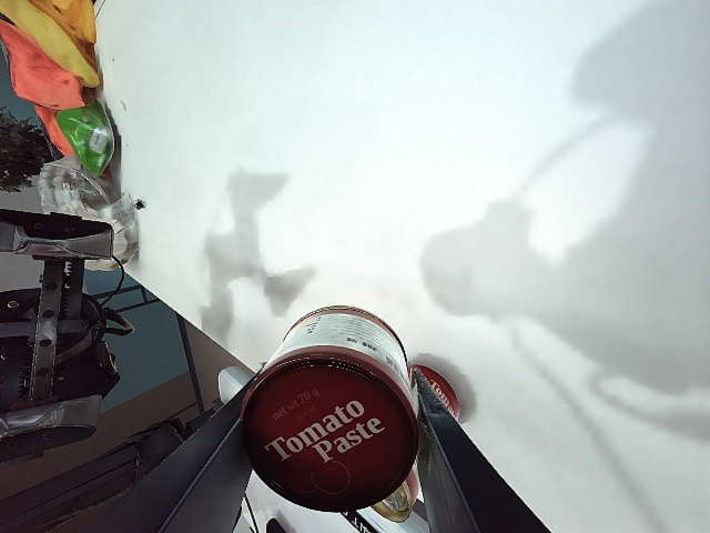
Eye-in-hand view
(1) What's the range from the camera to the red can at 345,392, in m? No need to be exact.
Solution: Approx. 0.07 m
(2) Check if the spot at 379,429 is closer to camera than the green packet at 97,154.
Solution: Yep
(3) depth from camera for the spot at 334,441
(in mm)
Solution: Approx. 76 mm
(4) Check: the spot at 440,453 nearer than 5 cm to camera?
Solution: Nope
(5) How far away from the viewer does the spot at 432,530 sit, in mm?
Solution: Approx. 75 mm
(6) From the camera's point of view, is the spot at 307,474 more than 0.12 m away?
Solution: Nope
